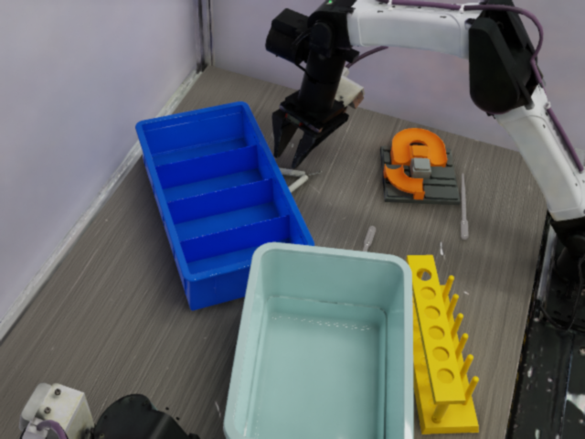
what is distance of point [67, 340] to the camera
Tell me briefly.
Estimated at 102.3 cm.
Can you tell how much farther the camera is from the white clay triangle at [291, 172] than from the yellow test tube rack at [431, 313]? Tell me briefly.
Just about 18.3 cm.
depth of the blue divided box at [189, 157]
Tell me briefly.
The camera is 126.3 cm from the blue divided box at [189, 157].
How far does the gray ridged block at [433, 181] lie from the point of view of this shot? Tell me briefly.
124.2 cm, roughly.
what depth is point [409, 190] at
Tell me briefly.
It's about 120.5 cm away.
Let me know the depth of point [232, 251]. Tell me briefly.
Its depth is about 113.1 cm.
Now determine: point [384, 106] or point [377, 319], which is farther from the camera? Tell me briefly.
Probably point [384, 106].
Distance of the white clay triangle at [291, 172] relative to point [67, 340]? Tell me briefly.
roughly 46.7 cm
